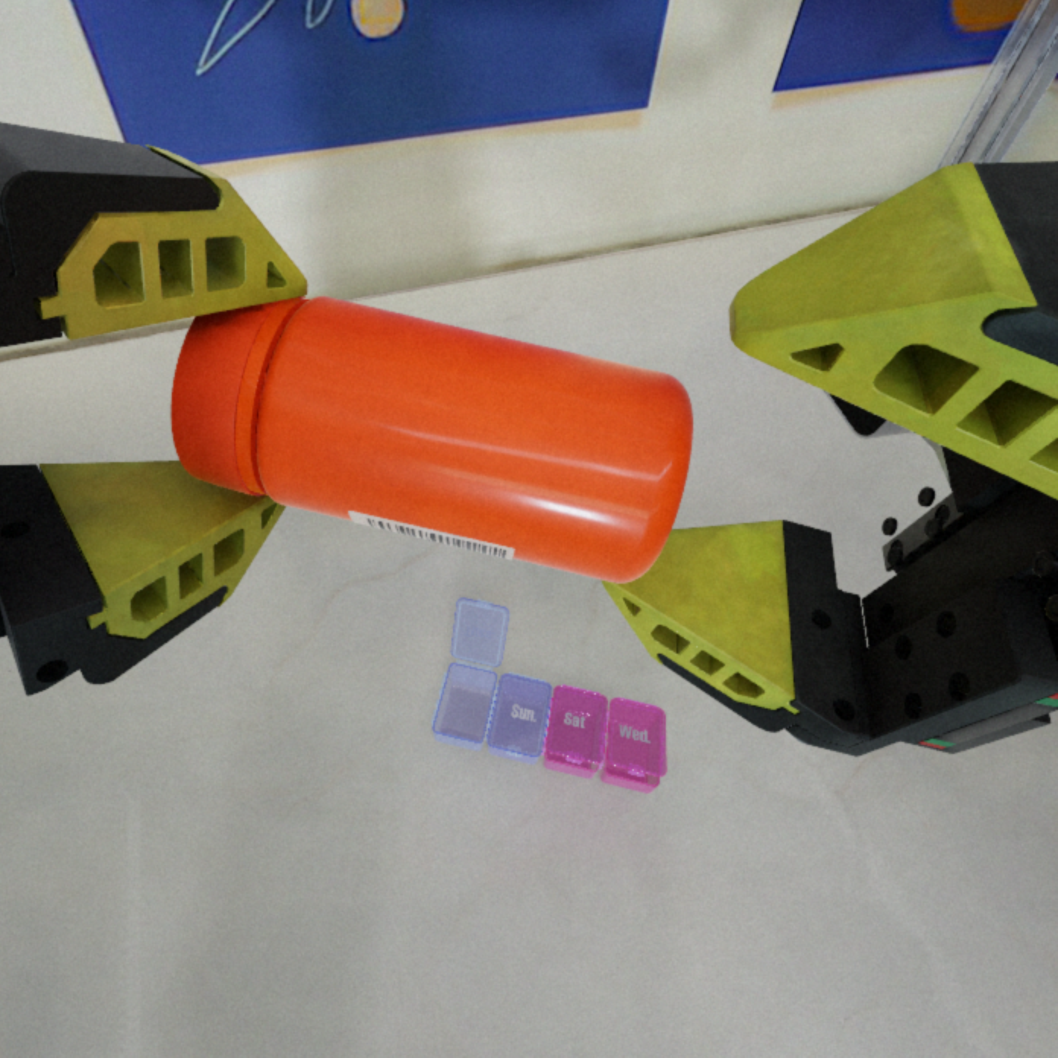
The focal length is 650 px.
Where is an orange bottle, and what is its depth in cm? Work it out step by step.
Pixel: (391, 447)
Edge pixels: (260, 392), (683, 487)
Size in pixels = sqrt((683 - 260)^2 + (487 - 392)^2) = 434 px
Physical size: about 9.1 cm
Distance = focal length * physical size / size in pixels = 650 * 9.1 / 434 = 13.6 cm
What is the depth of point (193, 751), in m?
0.343
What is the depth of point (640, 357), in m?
0.549
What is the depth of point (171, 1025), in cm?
27.3
